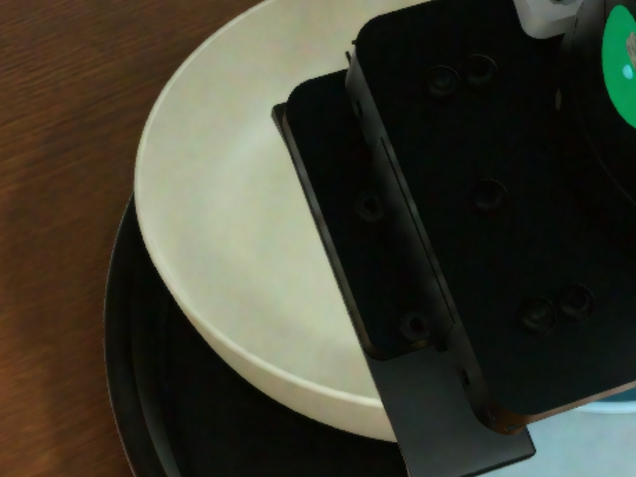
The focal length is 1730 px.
depth from camera for the surface at <592, 408>
0.31 m
For this image, is the surface at <252, 201> less than 0.9 m away from the camera?
Yep
Out of the surface at <157, 452> and the surface at <602, 405>, which one is the farther away?
The surface at <157, 452>
Depth to the surface at <222, 347>, please.
0.52 m
